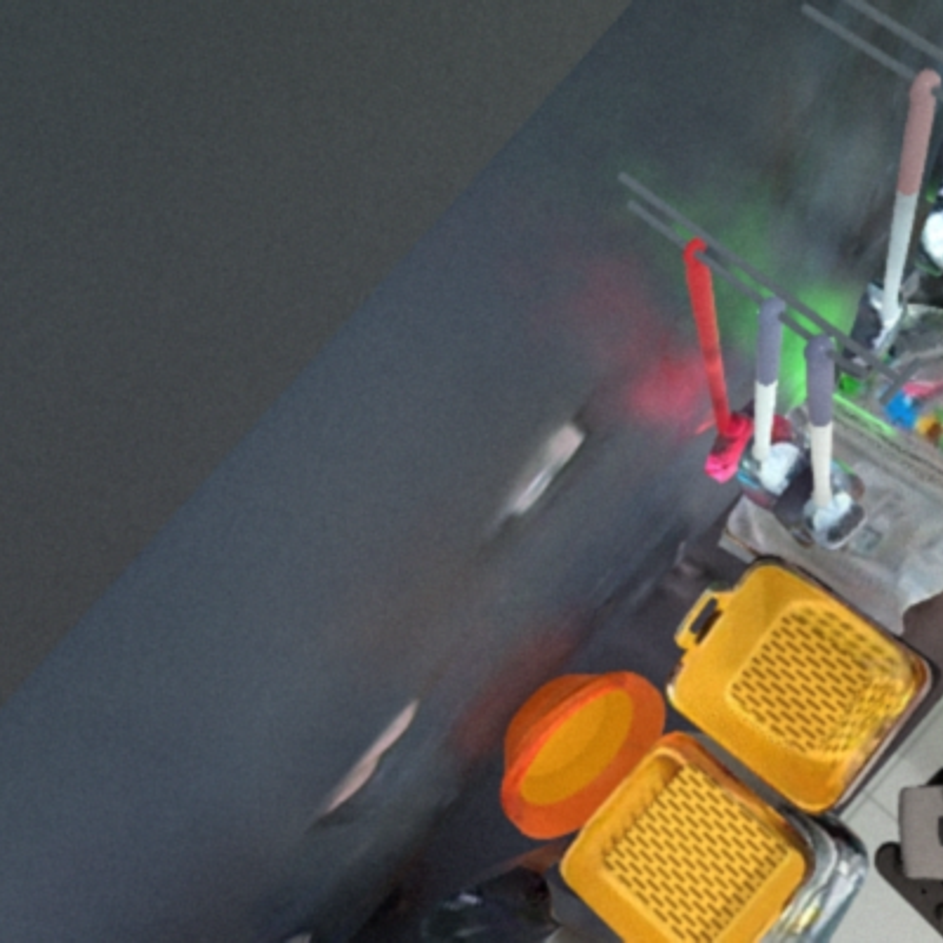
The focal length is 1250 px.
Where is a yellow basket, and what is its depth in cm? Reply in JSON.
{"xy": [746, 861], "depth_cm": 147.6}
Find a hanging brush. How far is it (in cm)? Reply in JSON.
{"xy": [871, 324], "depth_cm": 123.5}
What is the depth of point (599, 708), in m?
1.72
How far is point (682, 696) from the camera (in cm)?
141.6
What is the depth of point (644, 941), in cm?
140.2
